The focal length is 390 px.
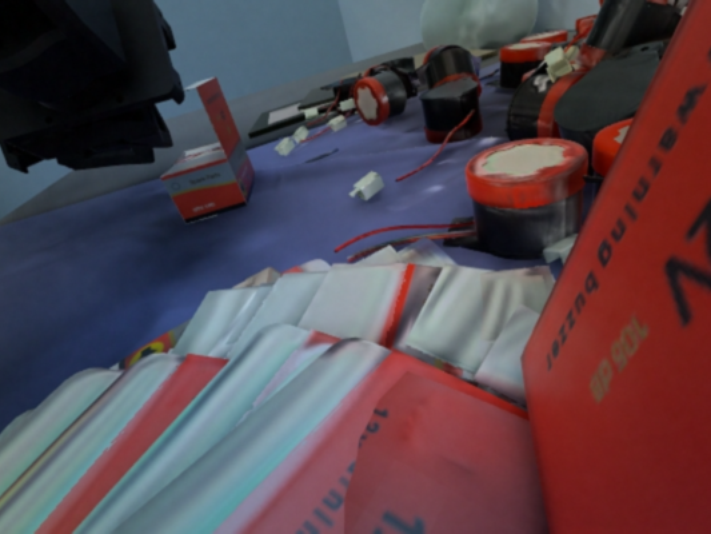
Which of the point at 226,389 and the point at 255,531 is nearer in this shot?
the point at 255,531

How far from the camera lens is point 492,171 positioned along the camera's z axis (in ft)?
0.55

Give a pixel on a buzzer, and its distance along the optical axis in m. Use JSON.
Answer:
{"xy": [540, 214], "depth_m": 0.159}

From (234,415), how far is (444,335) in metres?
0.06

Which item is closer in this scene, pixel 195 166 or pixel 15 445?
pixel 15 445

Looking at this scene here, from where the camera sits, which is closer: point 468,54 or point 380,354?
point 380,354

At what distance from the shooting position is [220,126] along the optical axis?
1.051ft

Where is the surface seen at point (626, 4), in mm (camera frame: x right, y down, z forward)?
(155, -150, 211)

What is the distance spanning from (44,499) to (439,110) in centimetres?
32.7

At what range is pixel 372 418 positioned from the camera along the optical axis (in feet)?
0.25

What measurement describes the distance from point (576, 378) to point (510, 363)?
32mm

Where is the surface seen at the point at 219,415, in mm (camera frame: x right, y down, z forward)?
(-30, 33, 88)

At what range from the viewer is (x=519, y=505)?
6.0cm

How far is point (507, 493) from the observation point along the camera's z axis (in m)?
0.06

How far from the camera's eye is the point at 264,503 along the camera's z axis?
6.6cm

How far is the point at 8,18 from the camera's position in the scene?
0.579ft

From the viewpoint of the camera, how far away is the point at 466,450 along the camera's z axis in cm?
6.8

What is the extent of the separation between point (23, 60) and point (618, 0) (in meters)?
0.30
